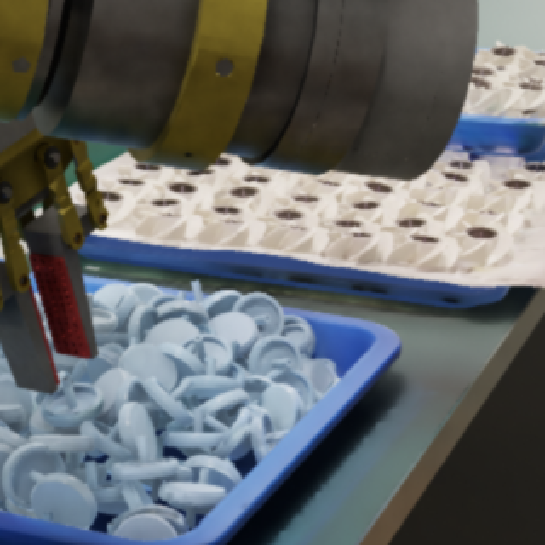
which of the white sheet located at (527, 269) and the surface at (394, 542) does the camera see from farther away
The surface at (394, 542)

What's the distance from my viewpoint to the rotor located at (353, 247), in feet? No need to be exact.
~4 ft

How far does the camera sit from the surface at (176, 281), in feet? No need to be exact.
~4 ft

